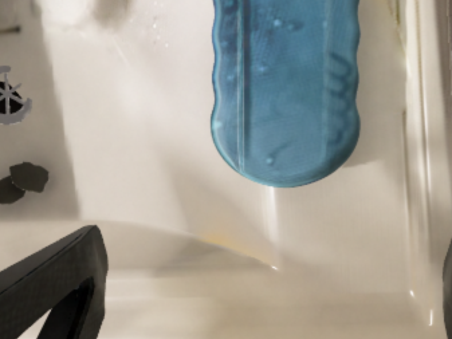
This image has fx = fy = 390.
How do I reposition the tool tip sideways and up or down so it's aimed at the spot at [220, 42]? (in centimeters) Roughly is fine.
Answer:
2 centimeters left and 3 centimeters up.
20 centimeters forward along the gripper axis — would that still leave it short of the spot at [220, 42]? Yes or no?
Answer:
No.
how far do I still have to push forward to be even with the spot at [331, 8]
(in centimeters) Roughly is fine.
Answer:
Approx. 9 centimeters.
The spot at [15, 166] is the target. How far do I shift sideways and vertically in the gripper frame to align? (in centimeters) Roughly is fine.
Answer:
19 centimeters left and 9 centimeters down.
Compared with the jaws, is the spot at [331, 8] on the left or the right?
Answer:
Right.
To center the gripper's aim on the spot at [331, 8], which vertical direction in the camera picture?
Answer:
Up.
